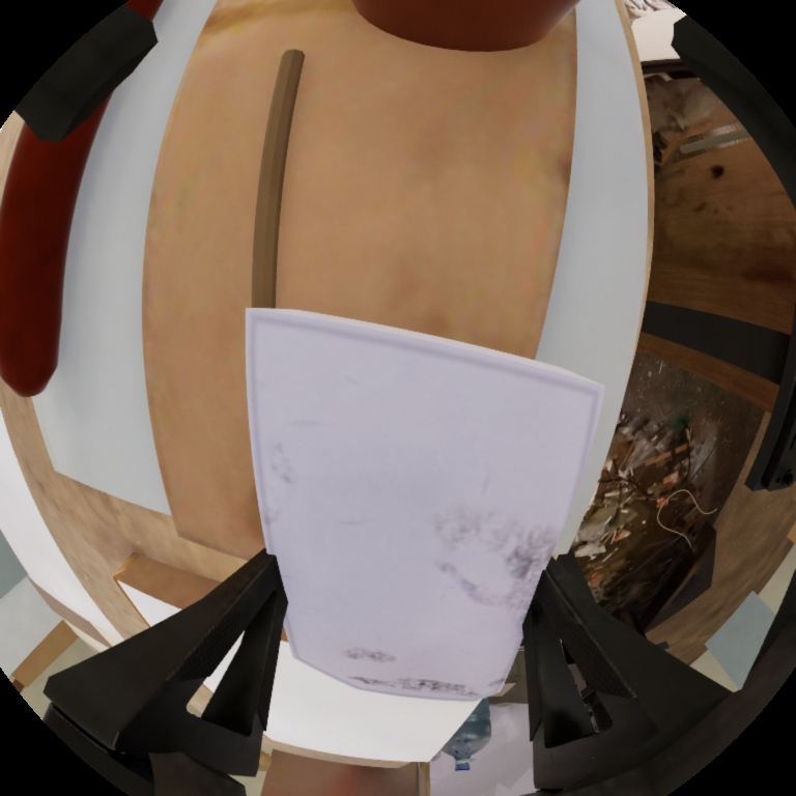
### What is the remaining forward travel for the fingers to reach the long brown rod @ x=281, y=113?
2.2 in

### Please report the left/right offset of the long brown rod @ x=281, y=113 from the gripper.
Left by 1.9 in

